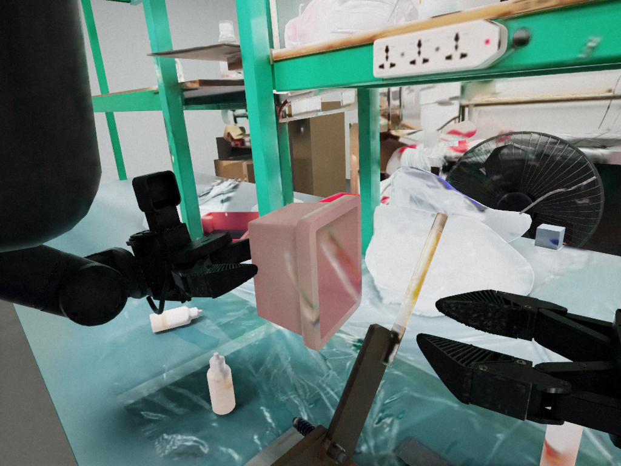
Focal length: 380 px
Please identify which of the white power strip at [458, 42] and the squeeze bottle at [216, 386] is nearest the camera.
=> The white power strip.
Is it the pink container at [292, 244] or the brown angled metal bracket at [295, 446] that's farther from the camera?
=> The brown angled metal bracket.
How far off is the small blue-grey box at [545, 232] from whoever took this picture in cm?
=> About 111.9 centimetres.
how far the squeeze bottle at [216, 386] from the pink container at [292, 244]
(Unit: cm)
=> About 32.6 centimetres.
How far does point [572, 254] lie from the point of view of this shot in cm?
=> About 107.8 centimetres.
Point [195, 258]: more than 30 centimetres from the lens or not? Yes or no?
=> Yes.
